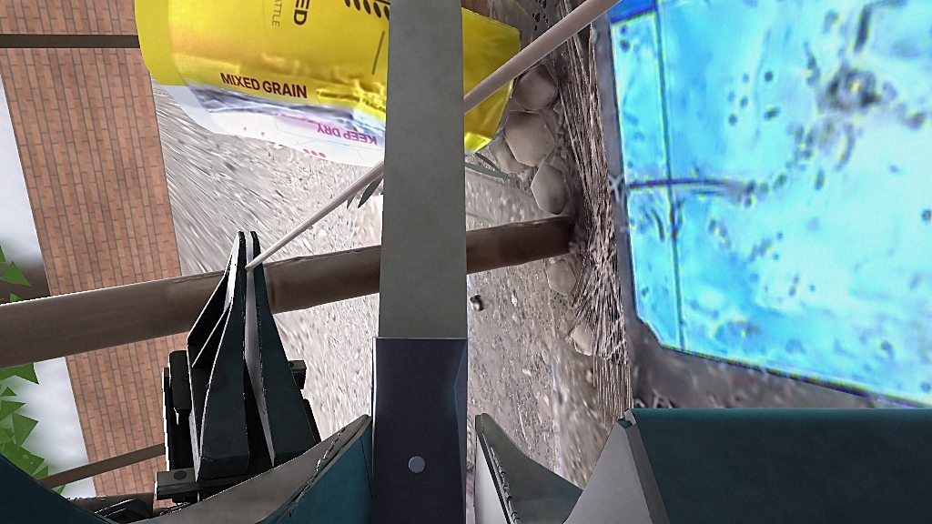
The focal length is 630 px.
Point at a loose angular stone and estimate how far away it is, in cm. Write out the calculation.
Location: (558, 269)
Edge pixels: (552, 263), (569, 294)
Span in pixels = sqrt((569 - 552)^2 + (294 - 263)^2) = 35 px
Real span: about 6.5 cm
Depth = focal length * real span / span in pixels = 630 * 6.5 / 35 = 117.0 cm
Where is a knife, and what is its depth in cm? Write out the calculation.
Location: (420, 225)
Edge pixels: (380, 261), (466, 262)
Span in pixels = sqrt((466 - 380)^2 + (262 - 261)^2) = 86 px
Real span: about 1.8 cm
Depth = focal length * real span / span in pixels = 630 * 1.8 / 86 = 13.2 cm
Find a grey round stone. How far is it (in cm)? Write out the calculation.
Location: (531, 94)
Edge pixels: (514, 100), (554, 80)
Span in pixels = sqrt((554 - 514)^2 + (100 - 80)^2) = 45 px
Real span: about 7.7 cm
Depth = focal length * real span / span in pixels = 630 * 7.7 / 45 = 107.8 cm
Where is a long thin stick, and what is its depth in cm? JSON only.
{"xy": [517, 63], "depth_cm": 12.2}
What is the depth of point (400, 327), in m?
0.13
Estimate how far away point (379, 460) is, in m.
0.13
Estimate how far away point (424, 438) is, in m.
0.13
